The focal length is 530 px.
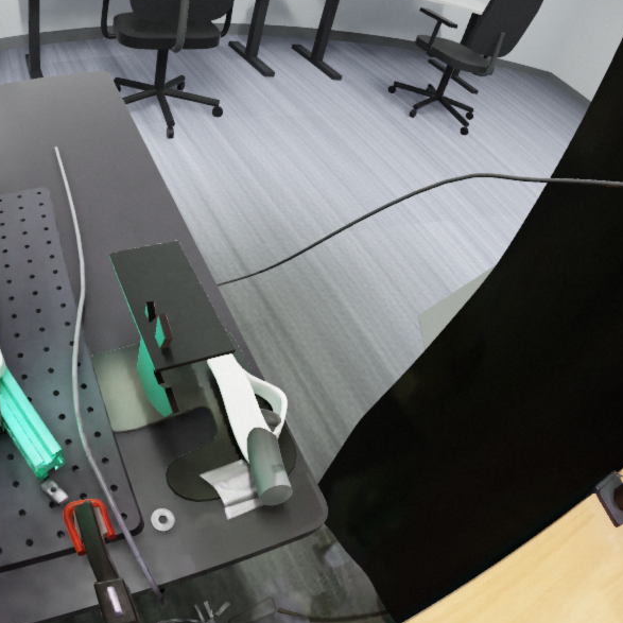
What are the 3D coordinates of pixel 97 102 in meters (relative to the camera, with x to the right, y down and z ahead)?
(-0.350, -0.363, 0.805)

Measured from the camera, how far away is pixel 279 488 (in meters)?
0.377

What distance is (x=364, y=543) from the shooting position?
116.6cm

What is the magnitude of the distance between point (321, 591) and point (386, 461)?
1.405ft

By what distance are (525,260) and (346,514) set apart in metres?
0.797

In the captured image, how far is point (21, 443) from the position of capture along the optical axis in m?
0.350

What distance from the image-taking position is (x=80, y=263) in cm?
53.9

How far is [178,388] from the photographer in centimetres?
46.3

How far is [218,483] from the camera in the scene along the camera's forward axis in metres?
0.404

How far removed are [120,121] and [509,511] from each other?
878 millimetres

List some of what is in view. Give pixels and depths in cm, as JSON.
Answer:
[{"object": "cylinder", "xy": [256, 434], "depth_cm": 41.2}]

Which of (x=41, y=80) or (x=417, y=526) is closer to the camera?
(x=41, y=80)

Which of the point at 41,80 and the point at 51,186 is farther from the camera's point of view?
the point at 41,80

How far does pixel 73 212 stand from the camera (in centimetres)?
59.1

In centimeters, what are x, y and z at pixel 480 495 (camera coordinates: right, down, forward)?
(29.1, 30.2, 83.2)

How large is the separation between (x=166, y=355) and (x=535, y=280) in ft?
1.616

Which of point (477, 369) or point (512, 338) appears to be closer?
point (512, 338)

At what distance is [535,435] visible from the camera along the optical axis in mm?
709
